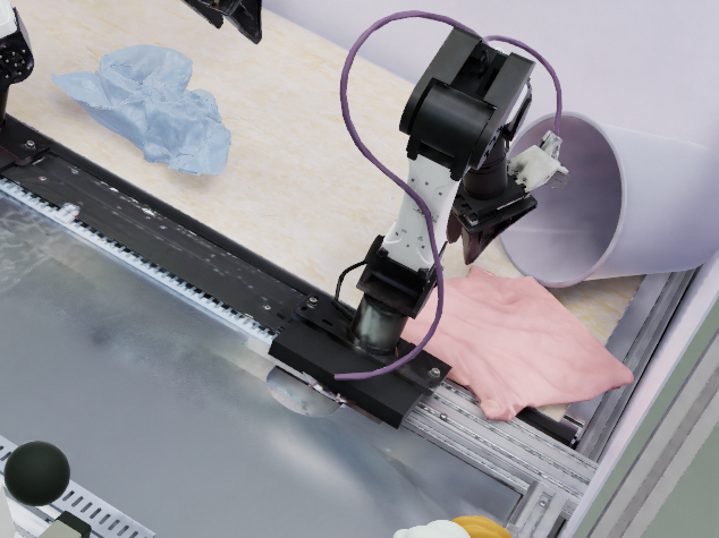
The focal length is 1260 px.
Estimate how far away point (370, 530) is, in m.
1.33
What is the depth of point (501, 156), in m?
1.58
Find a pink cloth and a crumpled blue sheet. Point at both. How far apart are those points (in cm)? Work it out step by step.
Pink cloth: pixel (478, 338), depth ≈ 162.2 cm
Crumpled blue sheet: pixel (134, 83), depth ≈ 178.9 cm
Offset in the image plane ≈ 58.6 cm
Depth offset = 178.9 − 162.2 = 16.7 cm
Distance = √(offset in the image plane² + depth offset²) = √(58.6² + 16.7²) = 60.9 cm
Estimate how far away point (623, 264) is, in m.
1.76
